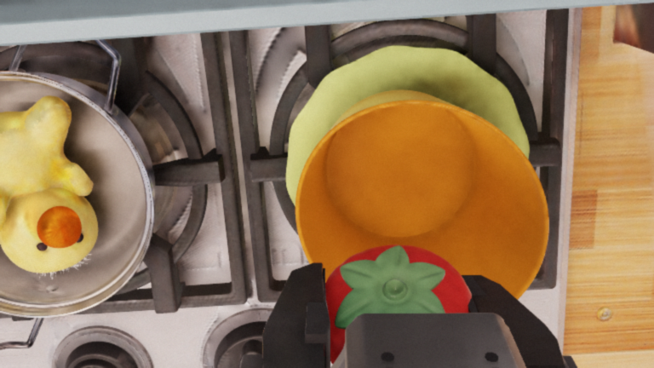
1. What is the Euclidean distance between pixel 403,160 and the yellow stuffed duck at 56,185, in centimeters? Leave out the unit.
13.5
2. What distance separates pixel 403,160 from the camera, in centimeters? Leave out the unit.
28.4
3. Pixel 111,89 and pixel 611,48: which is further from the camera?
pixel 611,48
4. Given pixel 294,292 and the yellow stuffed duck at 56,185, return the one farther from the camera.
yellow stuffed duck at 56,185
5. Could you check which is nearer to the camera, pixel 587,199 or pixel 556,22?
pixel 556,22
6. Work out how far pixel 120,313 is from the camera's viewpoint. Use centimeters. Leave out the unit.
34.1
